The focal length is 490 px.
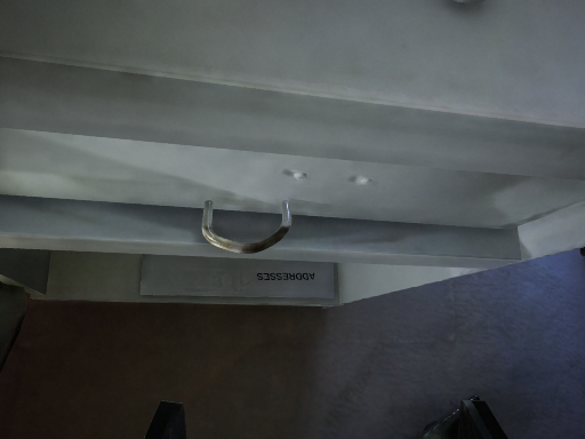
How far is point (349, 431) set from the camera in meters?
0.782

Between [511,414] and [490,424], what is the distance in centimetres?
84.7

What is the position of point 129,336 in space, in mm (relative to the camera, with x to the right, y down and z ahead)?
(-243, 175, 729)

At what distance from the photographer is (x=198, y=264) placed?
0.694 meters

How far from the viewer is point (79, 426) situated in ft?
2.246

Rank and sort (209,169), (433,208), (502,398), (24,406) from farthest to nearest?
(502,398) → (24,406) → (433,208) → (209,169)

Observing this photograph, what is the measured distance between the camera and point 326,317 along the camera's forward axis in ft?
2.673

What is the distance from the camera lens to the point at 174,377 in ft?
2.401

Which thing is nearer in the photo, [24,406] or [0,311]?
[0,311]

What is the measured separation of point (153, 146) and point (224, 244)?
0.075m

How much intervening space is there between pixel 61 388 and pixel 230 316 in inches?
10.15

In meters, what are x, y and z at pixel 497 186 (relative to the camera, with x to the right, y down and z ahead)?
(0.113, -0.018, 0.268)

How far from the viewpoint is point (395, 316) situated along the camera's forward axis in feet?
2.782

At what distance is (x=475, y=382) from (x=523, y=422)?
114 millimetres

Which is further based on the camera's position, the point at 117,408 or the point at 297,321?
the point at 297,321

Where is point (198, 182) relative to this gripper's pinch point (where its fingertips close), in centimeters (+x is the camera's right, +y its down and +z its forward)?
(-5.9, -8.2, 9.4)

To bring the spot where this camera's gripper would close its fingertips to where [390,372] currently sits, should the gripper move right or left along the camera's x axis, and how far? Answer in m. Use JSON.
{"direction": "right", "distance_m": 0.156}

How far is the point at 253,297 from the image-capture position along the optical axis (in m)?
0.707

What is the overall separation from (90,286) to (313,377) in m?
0.370

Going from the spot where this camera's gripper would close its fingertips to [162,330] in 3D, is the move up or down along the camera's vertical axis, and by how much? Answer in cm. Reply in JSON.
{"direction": "down", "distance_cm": 10.8}

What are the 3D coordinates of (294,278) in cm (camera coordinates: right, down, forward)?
(0.3, 8.7, 72.3)

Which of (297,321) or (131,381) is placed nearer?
(131,381)

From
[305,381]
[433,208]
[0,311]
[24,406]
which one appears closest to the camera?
[433,208]

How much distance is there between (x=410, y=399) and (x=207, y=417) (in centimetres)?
33.8

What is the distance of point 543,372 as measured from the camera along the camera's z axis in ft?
2.950

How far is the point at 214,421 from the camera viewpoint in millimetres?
732

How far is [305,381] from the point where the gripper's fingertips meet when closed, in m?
0.647
